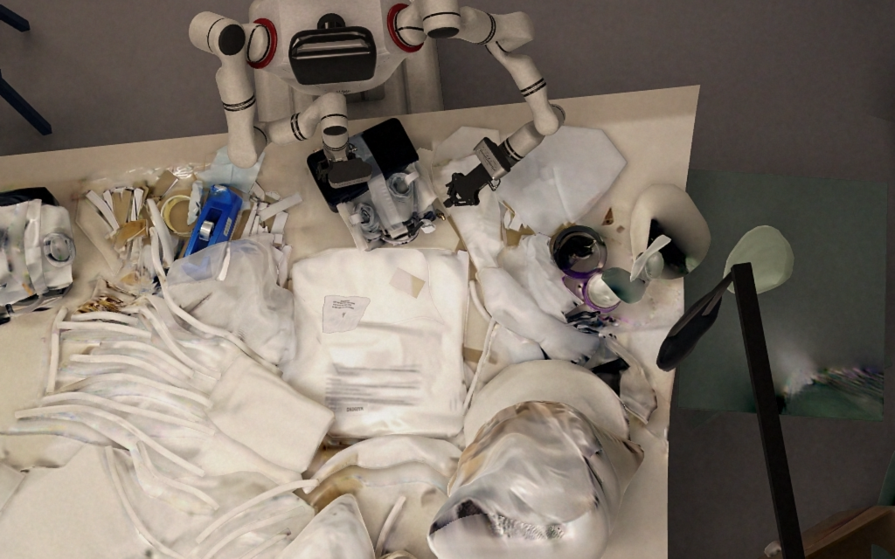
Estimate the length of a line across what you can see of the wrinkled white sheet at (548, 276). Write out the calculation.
Physical size ≈ 20.5 cm
Edge pixels: (518, 244), (577, 306)
Size in the image = sqrt((577 - 518)^2 + (306 - 244)^2) = 86 px
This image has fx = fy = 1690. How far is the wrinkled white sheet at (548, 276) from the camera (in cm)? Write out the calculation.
Depth = focal length * physical size / size in the image = 1690 * 20.5 / 86 = 402.8 cm
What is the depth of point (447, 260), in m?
3.984
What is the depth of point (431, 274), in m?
3.979
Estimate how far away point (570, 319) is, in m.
3.949
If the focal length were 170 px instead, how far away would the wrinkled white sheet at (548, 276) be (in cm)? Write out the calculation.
Depth = focal length * physical size / size in the image = 170 * 20.5 / 86 = 40.5 cm
